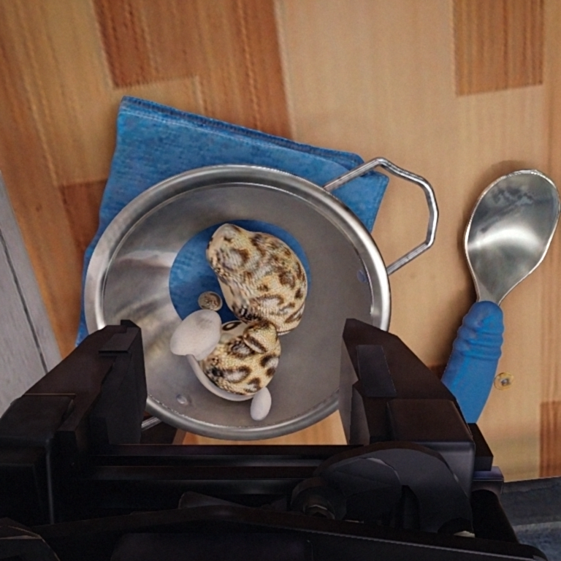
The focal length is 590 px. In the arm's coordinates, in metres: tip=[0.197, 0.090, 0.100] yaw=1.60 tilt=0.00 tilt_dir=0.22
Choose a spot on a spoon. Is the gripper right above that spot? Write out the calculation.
Spoon: at (518, 239)
Spot straight below the gripper: (250, 298)
Error right in the picture ≈ 0.098 m
Error up in the picture ≈ 0.008 m
Picture right, in the arm's axes = (cos(yaw), sin(yaw)) = (cos(1.60), sin(1.60)) = (-0.029, 1.000)
Picture up, in the arm's axes = (-sin(yaw), cos(yaw)) = (-1.000, -0.029)
Move = error right * picture right + error up * picture up = 0.098 * (-0.029, 1.000) + 0.008 * (-1.000, -0.029) = (-0.011, 0.098) m
Goal = tip + move = (0.197, 0.090) + (-0.011, 0.098) = (0.186, 0.188) m
Length of the move = sqrt((-0.011)^2 + 0.098^2) = 0.099 m
Lined up (within 0.02 m)? 0.099 >= 0.02, so no
